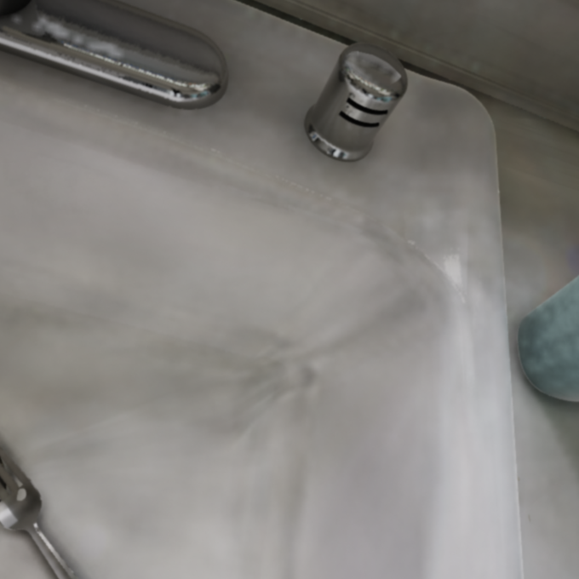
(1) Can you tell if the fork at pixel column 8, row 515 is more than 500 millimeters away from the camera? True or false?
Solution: false
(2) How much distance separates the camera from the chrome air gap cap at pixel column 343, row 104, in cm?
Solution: 27.8 centimeters
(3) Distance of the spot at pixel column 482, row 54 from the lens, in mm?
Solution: 387 millimeters
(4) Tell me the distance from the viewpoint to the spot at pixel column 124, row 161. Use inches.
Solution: 10.9 inches
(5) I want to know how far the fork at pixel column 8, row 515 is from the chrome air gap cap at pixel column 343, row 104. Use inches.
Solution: 13.4 inches
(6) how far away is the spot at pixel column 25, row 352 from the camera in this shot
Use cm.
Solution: 38.3 centimeters
